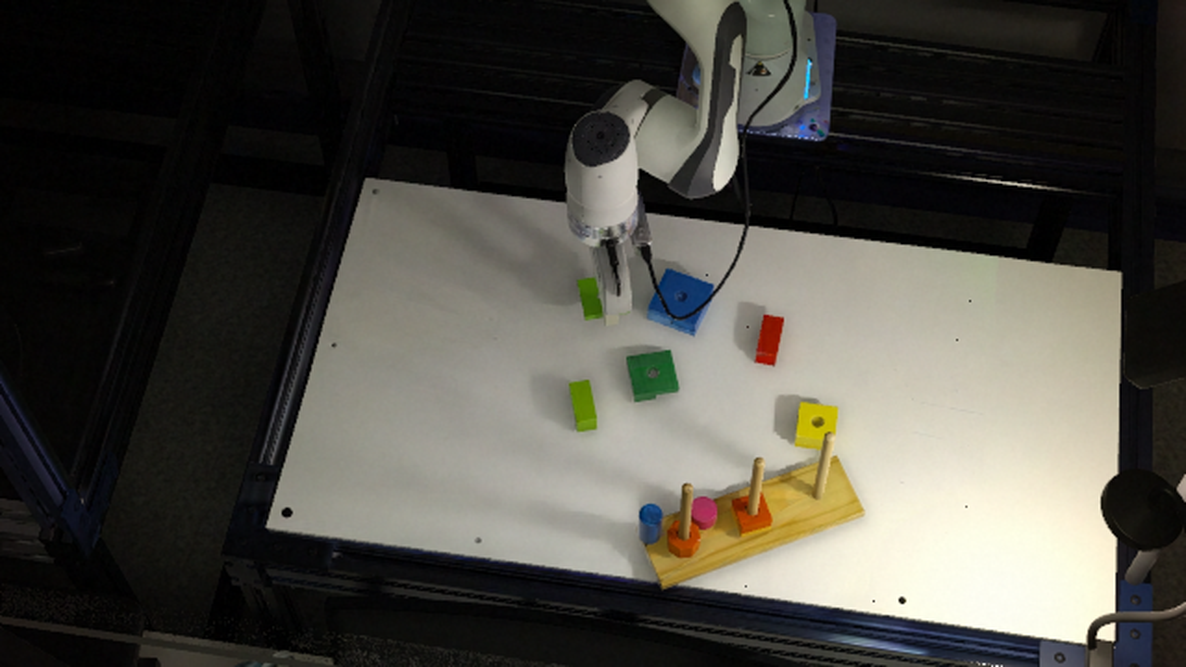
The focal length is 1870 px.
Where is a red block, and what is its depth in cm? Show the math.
Pixel: (764, 356)
Endpoints: (764, 364), (774, 316)
Size in pixels = √((774 − 764)² + (364 − 316)²) = 49 px
True size ≈ 6.6 cm
Depth = focal length × true size / size in pixels = 1870 × 6.6 / 49 = 251.9 cm
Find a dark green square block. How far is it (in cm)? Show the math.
Pixel: (636, 375)
Endpoints: (630, 379), (676, 370)
Size in pixels = √((676 − 630)² + (379 − 370)²) = 47 px
True size ≈ 6.2 cm
Depth = focal length × true size / size in pixels = 1870 × 6.2 / 47 = 246.7 cm
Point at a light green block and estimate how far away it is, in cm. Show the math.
Pixel: (580, 412)
Endpoints: (578, 381), (587, 429)
Size in pixels = √((587 − 578)² + (429 − 381)²) = 49 px
True size ≈ 6.5 cm
Depth = focal length × true size / size in pixels = 1870 × 6.5 / 49 = 248.1 cm
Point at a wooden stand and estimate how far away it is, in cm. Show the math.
Pixel: (814, 486)
Endpoints: (643, 548), (846, 474)
Size in pixels = √((846 − 643)² + (548 − 474)²) = 216 px
True size ≈ 27.9 cm
Depth = focal length × true size / size in pixels = 1870 × 27.9 / 216 = 241.5 cm
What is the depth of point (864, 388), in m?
2.468
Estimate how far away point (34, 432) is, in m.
2.209
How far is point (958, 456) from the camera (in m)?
2.416
